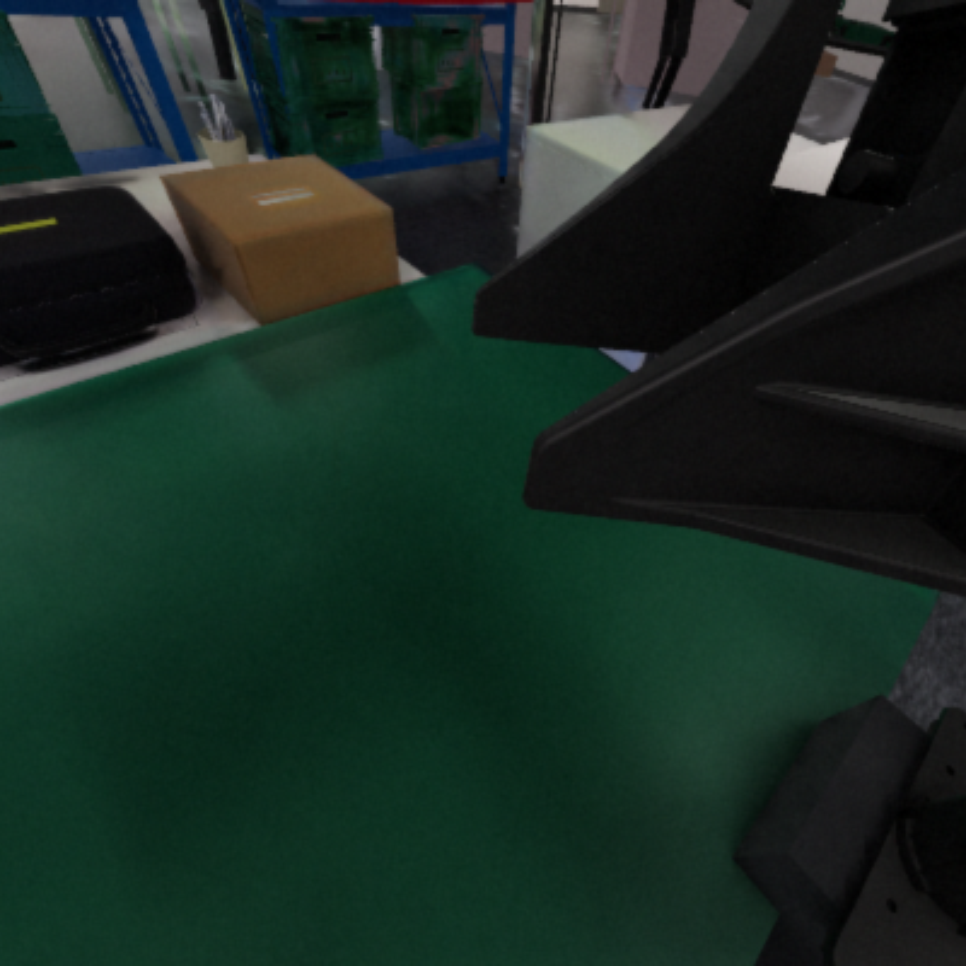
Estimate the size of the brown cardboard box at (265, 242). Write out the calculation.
Actual size ≈ 28.6 cm
Edge pixels: (193, 253), (393, 224)
Size in pixels = √((393 - 193)² + (253 - 224)²) = 202 px
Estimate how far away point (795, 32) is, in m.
0.12
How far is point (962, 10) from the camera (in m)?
0.10
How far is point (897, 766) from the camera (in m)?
0.33
